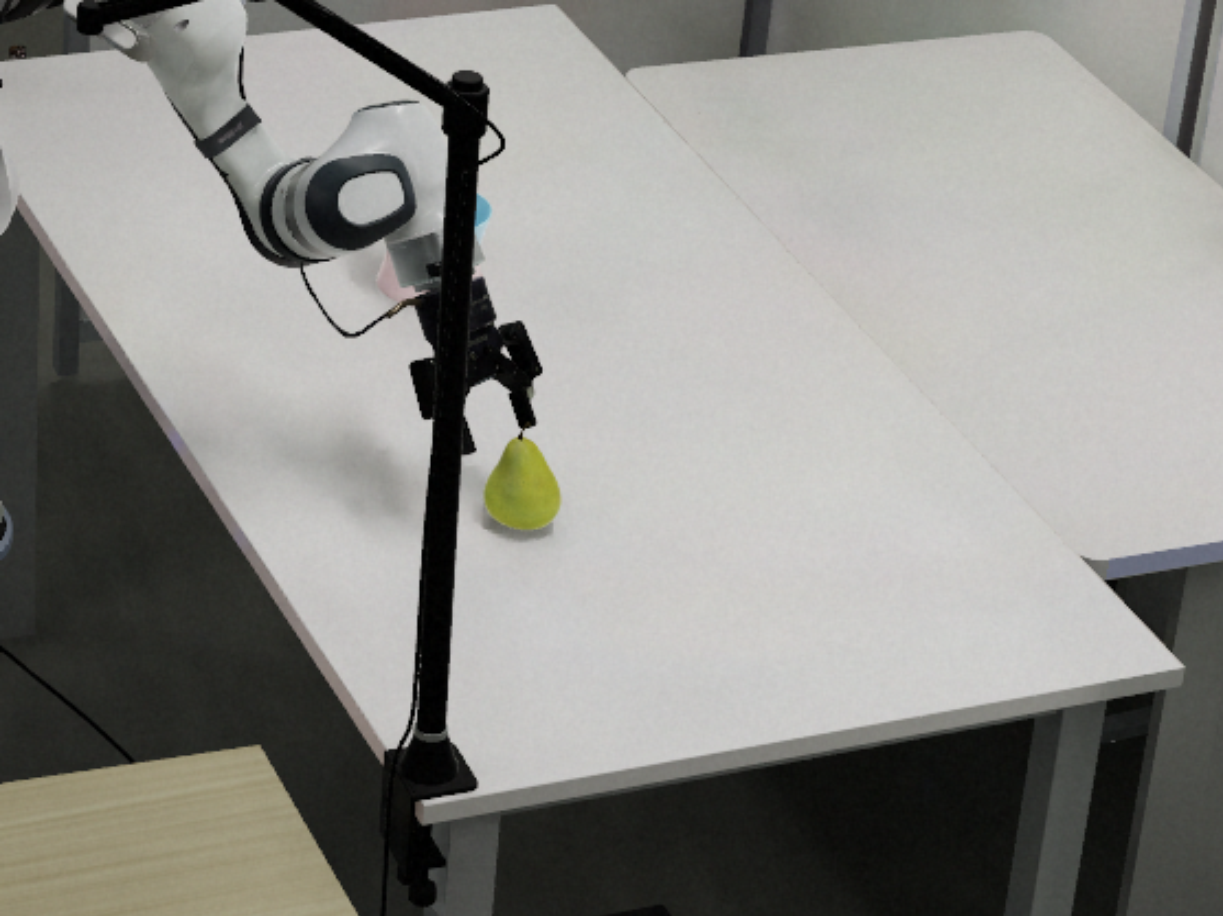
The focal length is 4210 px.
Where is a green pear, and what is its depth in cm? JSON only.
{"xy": [519, 506], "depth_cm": 418.4}
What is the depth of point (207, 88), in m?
4.048
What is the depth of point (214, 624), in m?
5.406
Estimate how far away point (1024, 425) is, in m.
4.521
